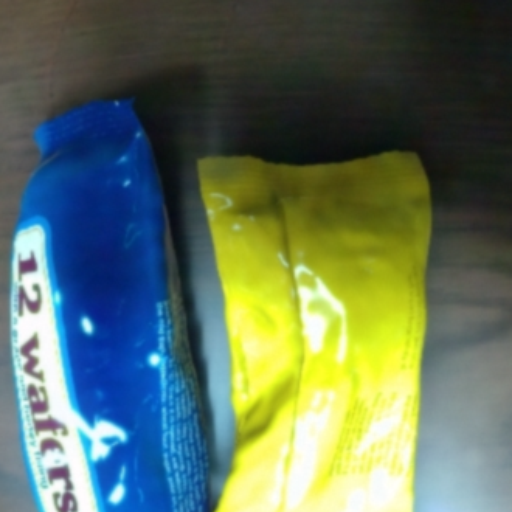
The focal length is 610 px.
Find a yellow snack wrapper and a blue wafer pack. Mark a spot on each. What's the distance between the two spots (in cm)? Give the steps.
Yellow snack wrapper: pixel (335, 335), depth ≈ 14.9 cm
Blue wafer pack: pixel (104, 461), depth ≈ 14.9 cm
Offset across the image ≈ 6.8 cm
Depth offset = 14.9 − 14.9 = 0.0 cm
Distance = √(offset across the image² + depth offset²) = √(6.8² + 0.0²) = 6.8 cm
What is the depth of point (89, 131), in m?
0.14
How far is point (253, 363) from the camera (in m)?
0.16
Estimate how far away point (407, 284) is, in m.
0.15
